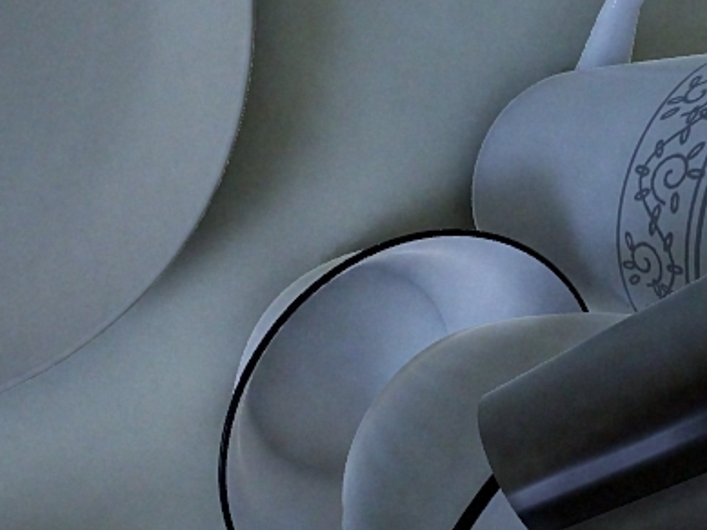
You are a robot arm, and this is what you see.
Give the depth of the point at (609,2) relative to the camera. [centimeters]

20.0 centimeters

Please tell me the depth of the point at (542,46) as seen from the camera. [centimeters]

22.3 centimeters

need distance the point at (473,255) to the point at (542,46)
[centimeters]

9.3 centimeters

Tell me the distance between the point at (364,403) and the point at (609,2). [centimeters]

14.7 centimeters

